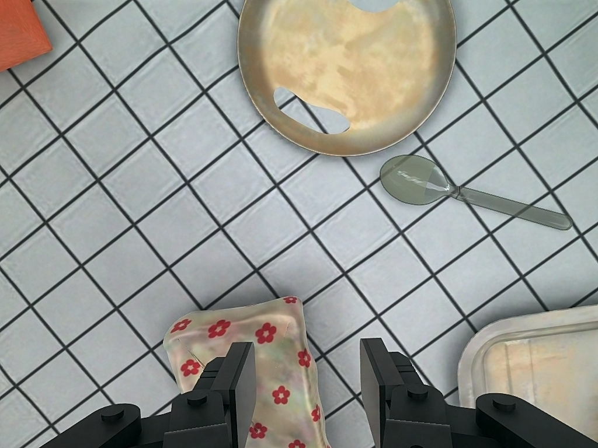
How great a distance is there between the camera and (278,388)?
11.28 inches

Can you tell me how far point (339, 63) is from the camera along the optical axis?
0.294 m

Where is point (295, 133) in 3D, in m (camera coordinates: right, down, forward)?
(-0.002, -0.058, 0.295)

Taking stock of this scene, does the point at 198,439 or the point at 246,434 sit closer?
the point at 198,439

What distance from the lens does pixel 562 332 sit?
309 millimetres

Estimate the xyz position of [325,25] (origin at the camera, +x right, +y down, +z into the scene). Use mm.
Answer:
(17, -127, 292)

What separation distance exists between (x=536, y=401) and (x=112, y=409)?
0.306 meters

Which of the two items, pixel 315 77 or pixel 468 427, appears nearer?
pixel 468 427

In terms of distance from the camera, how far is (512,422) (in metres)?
0.097

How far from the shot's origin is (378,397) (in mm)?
120

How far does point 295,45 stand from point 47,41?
15.9cm

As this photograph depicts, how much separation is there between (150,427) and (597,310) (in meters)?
0.292

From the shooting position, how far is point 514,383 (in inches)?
12.37

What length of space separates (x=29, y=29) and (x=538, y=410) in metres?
0.317

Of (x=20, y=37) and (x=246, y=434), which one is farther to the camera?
(x=20, y=37)

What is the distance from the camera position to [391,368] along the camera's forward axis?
0.417ft

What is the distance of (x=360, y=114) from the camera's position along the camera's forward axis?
29.7 centimetres
